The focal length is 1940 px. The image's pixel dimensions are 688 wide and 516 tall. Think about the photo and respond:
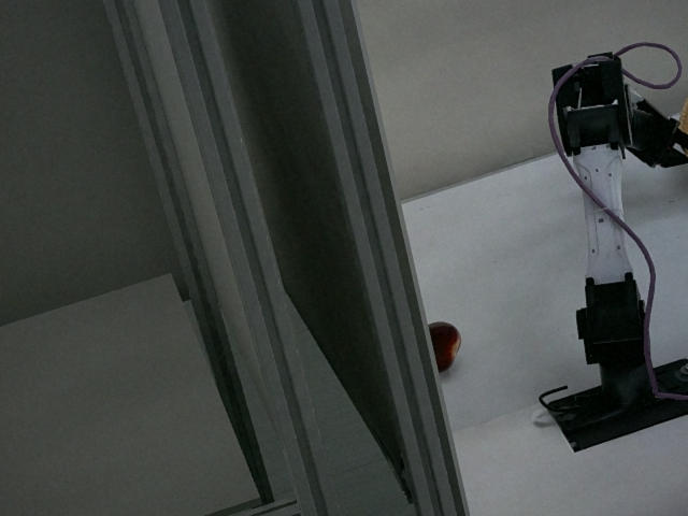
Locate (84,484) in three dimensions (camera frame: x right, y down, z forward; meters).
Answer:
(-0.353, 0.308, 2.634)

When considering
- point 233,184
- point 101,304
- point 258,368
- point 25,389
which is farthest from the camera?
point 101,304

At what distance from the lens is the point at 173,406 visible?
9.062 feet

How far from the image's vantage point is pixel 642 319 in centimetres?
245.5

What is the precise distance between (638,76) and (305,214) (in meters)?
0.822

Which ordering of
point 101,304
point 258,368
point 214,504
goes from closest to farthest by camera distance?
point 214,504
point 258,368
point 101,304

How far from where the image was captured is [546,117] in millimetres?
3205

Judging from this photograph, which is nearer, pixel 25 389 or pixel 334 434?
pixel 25 389

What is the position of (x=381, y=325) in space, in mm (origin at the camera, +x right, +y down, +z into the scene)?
(40, 72, 2074)

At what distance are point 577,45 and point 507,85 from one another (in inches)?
5.18

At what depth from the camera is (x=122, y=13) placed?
2.924m

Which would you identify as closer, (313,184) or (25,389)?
(313,184)

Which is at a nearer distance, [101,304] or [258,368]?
[258,368]

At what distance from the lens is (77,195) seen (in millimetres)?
3063

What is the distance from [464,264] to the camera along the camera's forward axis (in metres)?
2.943

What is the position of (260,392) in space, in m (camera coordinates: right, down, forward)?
(-0.121, 0.196, 2.820)

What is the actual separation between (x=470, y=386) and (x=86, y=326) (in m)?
0.700

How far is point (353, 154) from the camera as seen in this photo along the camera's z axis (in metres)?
1.997

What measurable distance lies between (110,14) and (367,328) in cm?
74.7

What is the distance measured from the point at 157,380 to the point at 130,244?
0.353 metres

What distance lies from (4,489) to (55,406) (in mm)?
202

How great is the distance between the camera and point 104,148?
3.042 m

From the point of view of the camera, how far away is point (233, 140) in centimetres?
189.7
